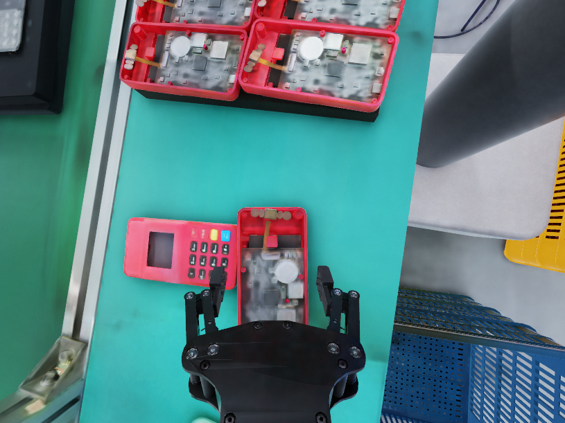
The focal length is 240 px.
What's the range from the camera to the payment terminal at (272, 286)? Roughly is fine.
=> 9 in from the camera.
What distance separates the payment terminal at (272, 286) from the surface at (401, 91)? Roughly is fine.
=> That's roughly 8 in.
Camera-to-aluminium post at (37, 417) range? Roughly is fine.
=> I'd estimate 8 in.
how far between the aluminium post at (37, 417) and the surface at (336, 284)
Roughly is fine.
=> Somewhere around 12 in.
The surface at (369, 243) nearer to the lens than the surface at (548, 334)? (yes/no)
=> Yes
